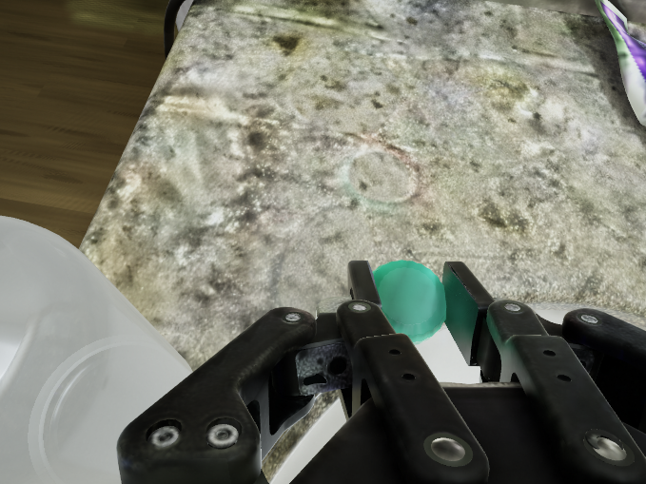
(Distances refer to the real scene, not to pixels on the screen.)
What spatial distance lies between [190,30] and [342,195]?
164 mm

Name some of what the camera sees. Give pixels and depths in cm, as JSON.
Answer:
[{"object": "black power cord", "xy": [167, 43], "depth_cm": 36.3}]

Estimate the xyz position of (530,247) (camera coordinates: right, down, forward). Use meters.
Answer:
(0.110, 0.003, 0.248)

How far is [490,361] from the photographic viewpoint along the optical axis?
13.2cm

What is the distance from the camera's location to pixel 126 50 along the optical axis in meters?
1.491

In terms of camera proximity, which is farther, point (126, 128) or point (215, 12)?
point (126, 128)

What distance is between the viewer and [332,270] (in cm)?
23.8

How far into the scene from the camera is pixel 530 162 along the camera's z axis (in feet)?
0.901

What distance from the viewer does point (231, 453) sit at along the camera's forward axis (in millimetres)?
79

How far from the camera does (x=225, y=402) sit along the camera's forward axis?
8.9 centimetres

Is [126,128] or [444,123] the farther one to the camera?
[126,128]

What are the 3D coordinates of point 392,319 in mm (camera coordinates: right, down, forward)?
(24, 27, 163)

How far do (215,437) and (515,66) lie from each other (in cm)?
31.3

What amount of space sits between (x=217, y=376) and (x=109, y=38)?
1707mm

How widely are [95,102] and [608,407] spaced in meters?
1.555

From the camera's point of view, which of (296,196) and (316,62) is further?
(316,62)

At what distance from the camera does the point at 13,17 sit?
1.543m

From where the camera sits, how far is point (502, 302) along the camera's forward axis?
13.2 centimetres
